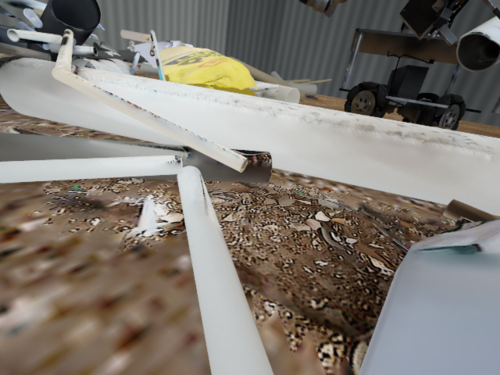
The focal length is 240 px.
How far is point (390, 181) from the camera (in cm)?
37.0
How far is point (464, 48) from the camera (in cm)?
50.3
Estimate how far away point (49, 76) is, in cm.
43.8
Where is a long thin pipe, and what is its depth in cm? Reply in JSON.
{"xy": [97, 92], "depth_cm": 35.4}
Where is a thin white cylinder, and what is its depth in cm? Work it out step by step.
Position in the image: (105, 168)
Edge pixels: (90, 158), (91, 178)
Size in pixels = sqrt((91 - 90)**2 + (178 - 158)**2) = 20 px
Real size ~ 2.3 cm
Depth = focal length * real size / size in pixels = 240 * 2.3 / 20 = 27.6 cm
